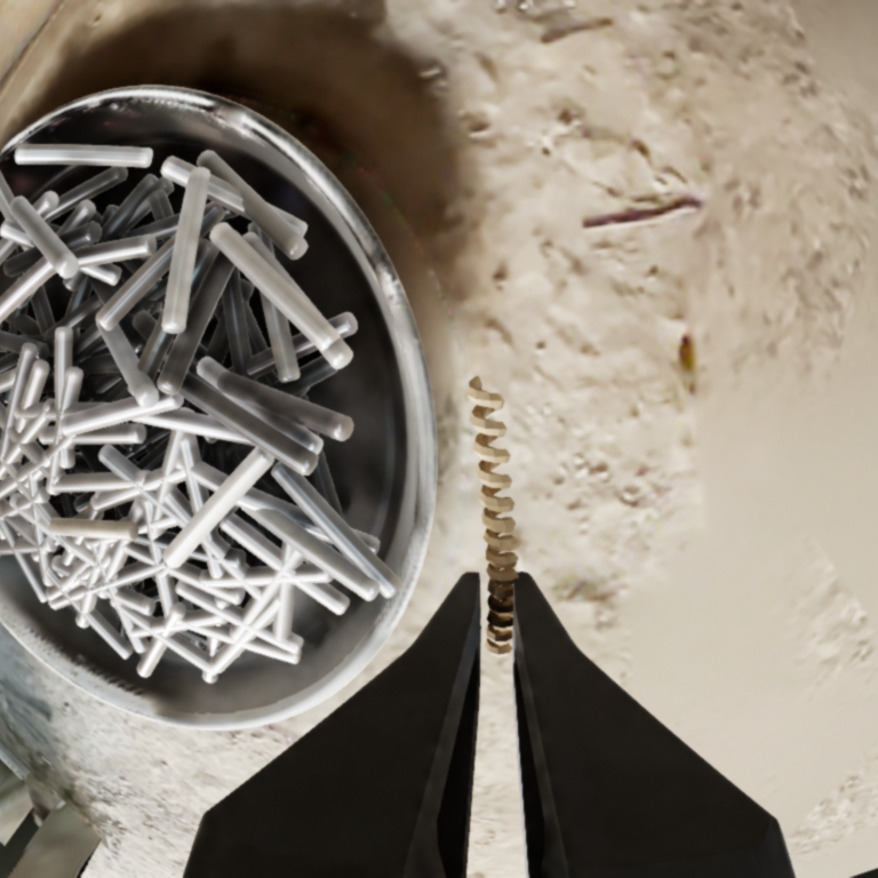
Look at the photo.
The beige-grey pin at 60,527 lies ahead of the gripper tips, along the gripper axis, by 2.1 inches.
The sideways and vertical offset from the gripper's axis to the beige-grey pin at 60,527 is 6.8 inches left and 1.2 inches down.
